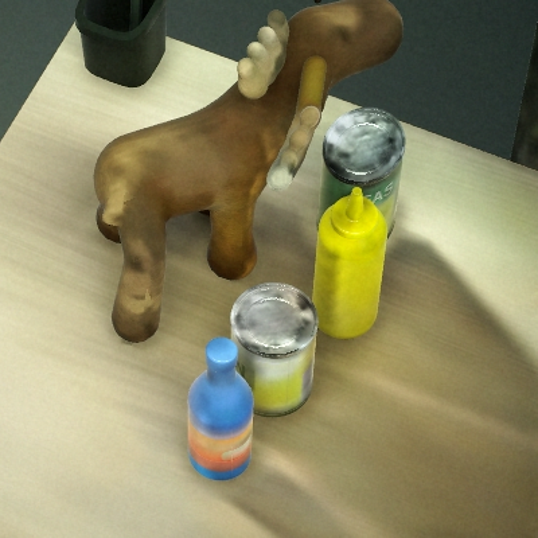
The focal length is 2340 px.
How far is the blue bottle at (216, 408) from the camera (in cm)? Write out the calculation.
Actual size ≈ 3.3 cm
Edges: (188, 408), (252, 408)
Size in the image = 252 − 188 = 64 px
Depth = focal length × actual size / size in the image = 2340 × 3.3 / 64 = 120.7 cm
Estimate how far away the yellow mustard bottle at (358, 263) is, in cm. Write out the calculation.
Actual size ≈ 3.5 cm
Edges: (316, 260), (383, 265)
Size in the image = √((383 − 316)² + (265 − 260)²) = 67 px
Depth = focal length × actual size / size in the image = 2340 × 3.5 / 67 = 122.2 cm
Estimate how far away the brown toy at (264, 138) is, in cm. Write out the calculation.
Actual size ≈ 19.0 cm
Edges: (123, 253), (403, 27)
Size in the image = √((403 − 123)² + (253 − 27)²) = 360 px
Depth = focal length × actual size / size in the image = 2340 × 19.0 / 360 = 123.5 cm
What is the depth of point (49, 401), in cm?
126.5
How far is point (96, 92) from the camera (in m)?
1.377
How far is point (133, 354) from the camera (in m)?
1.279
